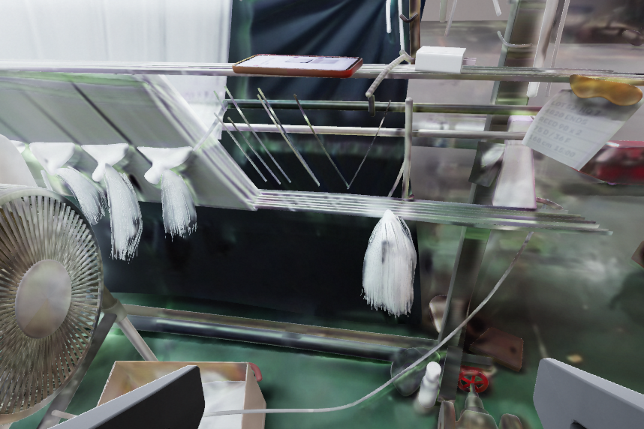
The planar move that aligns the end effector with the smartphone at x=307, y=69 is 0.070 metres to the left and 0.144 metres up.
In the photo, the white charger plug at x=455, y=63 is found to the right of the gripper.
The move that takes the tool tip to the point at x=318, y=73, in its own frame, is 0.056 metres to the left, 0.139 metres up and 0.383 metres forward.
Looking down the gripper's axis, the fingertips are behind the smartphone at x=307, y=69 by 0.385 metres.
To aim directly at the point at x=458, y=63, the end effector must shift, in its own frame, up.
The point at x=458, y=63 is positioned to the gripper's right.
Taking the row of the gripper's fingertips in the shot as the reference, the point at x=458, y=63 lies above it.
